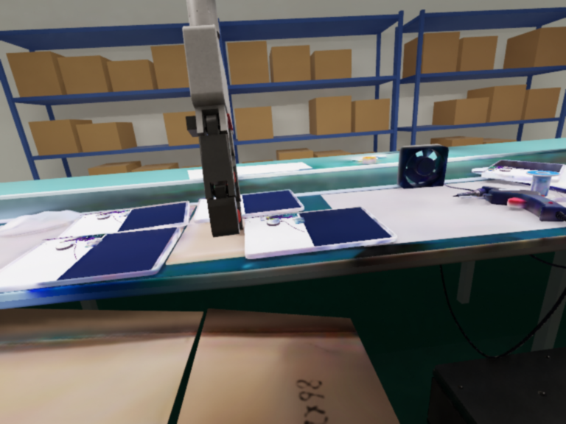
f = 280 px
Range to the blue-white rectangular panel at (346, 222) in centimeters?

53 centimetres

Pixel (23, 322) — depth in centimeters?

45 centimetres

How far back from the lens is the bag at (12, 231) in centimeters?

62 centimetres

Find the distance between the dark blue soldering gun at (551, 207) and the camera. In centimeters, please.

50 centimetres

Depth check: which is nearer the camera, the white rectangular sheet at (266, 168) or pixel (29, 407)?

pixel (29, 407)

Depth-wise, which is further back, pixel (345, 375) or pixel (338, 338)?

pixel (338, 338)

How long would a straight line from the white rectangular sheet at (266, 168) to the blue-white rectangular panel at (346, 222) be in centimeters?

83 centimetres

Can you see whether pixel (62, 316) or pixel (348, 364) is farther from the camera?

pixel (62, 316)

